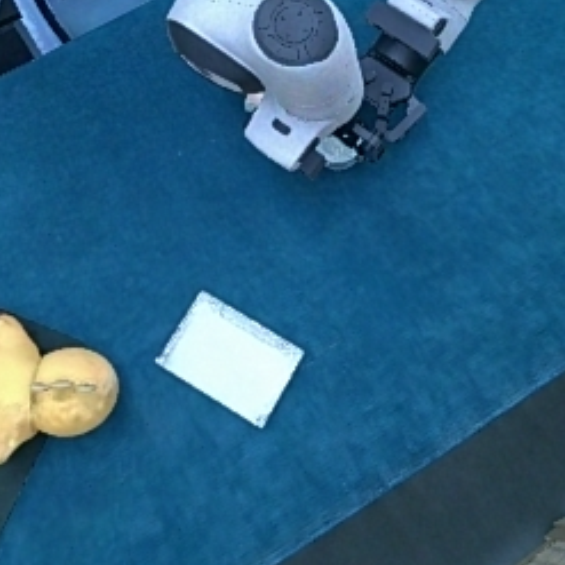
the white tray at <234, 378> to the point at <305, 108> straight line - 352 millimetres
deeper object, the point at <341, 428> vs the point at <305, 108> - the point at <341, 428>
sensor-to-white tray at <234, 378> distance - 964 millimetres
depth of the point at <110, 394> - 910 millimetres
range to the point at <502, 145> - 1025 millimetres
the point at <486, 140> z distance from camera - 1027 millimetres
